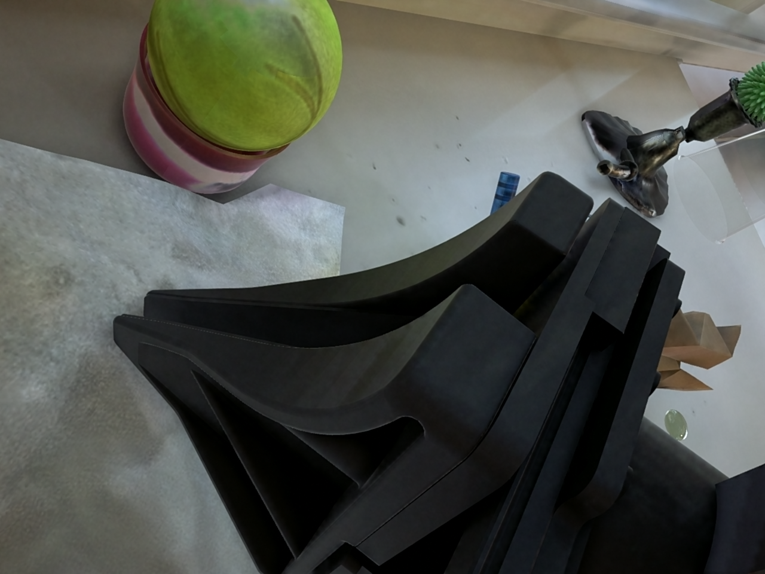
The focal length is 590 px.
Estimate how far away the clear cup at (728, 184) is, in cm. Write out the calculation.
Actual size: about 7.6 cm
Edge pixels: (716, 145), (743, 229)
Size in pixels = sqrt((743 - 716)^2 + (229 - 145)^2) = 88 px
Distance from the camera = focal length * actual size / size in pixels = 590 * 7.6 / 88 = 51.0 cm
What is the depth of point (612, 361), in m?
0.089
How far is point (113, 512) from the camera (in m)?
0.165
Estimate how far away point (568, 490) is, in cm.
7.2
